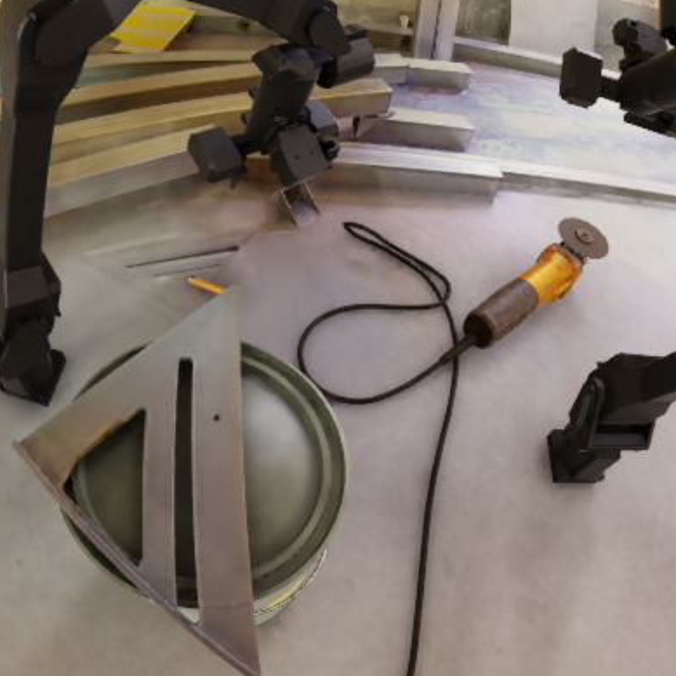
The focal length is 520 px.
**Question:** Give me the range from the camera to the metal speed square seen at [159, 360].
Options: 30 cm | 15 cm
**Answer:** 30 cm

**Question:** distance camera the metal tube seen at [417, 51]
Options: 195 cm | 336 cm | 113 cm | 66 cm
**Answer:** 113 cm

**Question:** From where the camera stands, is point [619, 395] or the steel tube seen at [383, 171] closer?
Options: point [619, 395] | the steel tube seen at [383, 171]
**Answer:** point [619, 395]

